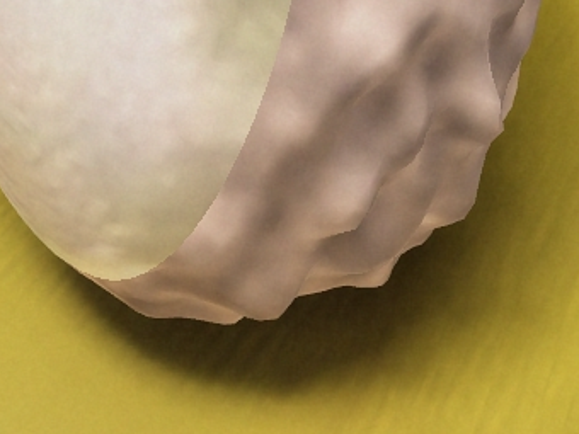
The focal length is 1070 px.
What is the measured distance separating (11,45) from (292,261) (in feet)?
0.163

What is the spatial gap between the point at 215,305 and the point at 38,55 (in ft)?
0.156

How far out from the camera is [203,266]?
15.0 centimetres

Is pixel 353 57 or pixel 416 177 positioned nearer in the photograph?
pixel 353 57

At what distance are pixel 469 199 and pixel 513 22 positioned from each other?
0.094 ft

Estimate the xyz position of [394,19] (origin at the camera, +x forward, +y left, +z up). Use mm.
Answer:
(133, -13, 25)

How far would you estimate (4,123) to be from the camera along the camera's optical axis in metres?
0.156

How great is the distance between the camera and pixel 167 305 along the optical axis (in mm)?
168

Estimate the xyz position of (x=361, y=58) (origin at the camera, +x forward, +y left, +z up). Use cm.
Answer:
(13.2, -0.9, 2.0)

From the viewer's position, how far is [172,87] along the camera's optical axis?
134 mm

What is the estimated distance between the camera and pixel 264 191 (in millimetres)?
141

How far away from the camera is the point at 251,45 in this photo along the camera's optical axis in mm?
131

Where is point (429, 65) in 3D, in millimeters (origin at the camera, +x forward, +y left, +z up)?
(145, -19, 21)

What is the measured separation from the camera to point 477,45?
14.5 centimetres

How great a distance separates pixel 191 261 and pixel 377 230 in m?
0.029

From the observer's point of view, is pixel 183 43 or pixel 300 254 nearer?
pixel 183 43

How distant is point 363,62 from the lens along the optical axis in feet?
0.435

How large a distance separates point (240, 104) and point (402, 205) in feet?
0.117

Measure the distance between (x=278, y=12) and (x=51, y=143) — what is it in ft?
0.131

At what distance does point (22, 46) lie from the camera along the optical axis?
0.145 m
